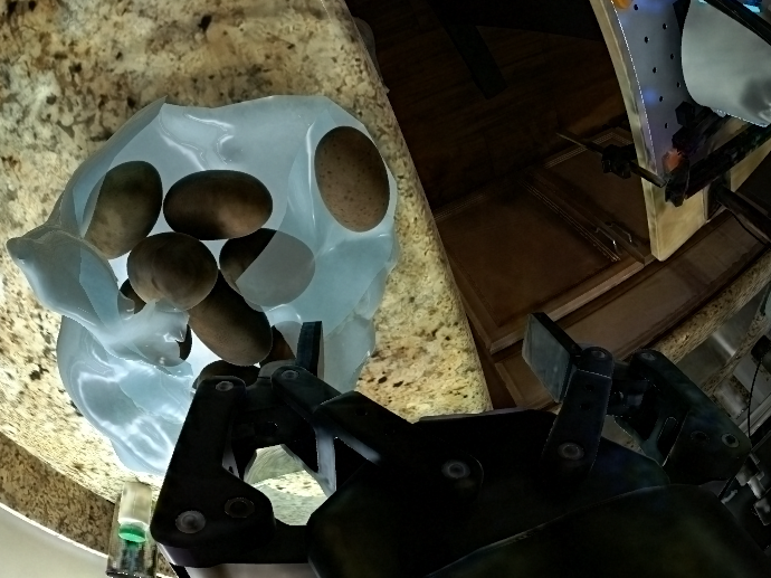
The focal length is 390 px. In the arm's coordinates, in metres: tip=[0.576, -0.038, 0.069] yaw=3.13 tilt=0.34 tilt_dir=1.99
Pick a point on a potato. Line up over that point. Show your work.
Potato: pixel (365, 182)
Where the gripper would land: (372, 219)
Offset right in the image ~ -0.005 m
Offset up in the image ~ 0.026 m
Image right, in the arm's axes = (cos(yaw), sin(yaw)) = (cos(3.13), sin(3.13)) = (-1.000, 0.012)
Image up, in the arm's axes = (-sin(yaw), cos(yaw)) = (-0.012, -1.000)
Move = offset right * image right + offset up * image up = -0.005 * (-1.000, 0.012) + 0.026 * (-0.012, -1.000) = (0.005, -0.026) m
Target = tip + move = (0.576, -0.038) + (0.005, -0.026) = (0.581, -0.064) m
Distance to move = sqrt(0.005**2 + (-0.026)**2) = 0.026 m
Lined up already (within 0.02 m)? 0.026 >= 0.02, so no
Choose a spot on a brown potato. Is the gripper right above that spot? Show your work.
Brown potato: pixel (169, 274)
Where the gripper would land: (372, 219)
Offset right in the image ~ -0.125 m
Offset up in the image ~ -0.004 m
Image right, in the arm's axes = (cos(yaw), sin(yaw)) = (cos(3.13), sin(3.13)) = (-1.000, 0.012)
Image up, in the arm's axes = (-sin(yaw), cos(yaw)) = (-0.012, -1.000)
Move = offset right * image right + offset up * image up = -0.125 * (-1.000, 0.012) + (-0.004) * (-0.012, -1.000) = (0.125, 0.003) m
Target = tip + move = (0.576, -0.038) + (0.125, 0.003) = (0.701, -0.035) m
Distance to move = sqrt(0.125**2 + 0.003**2) = 0.125 m
Lined up (within 0.02 m)? 0.125 >= 0.02, so no
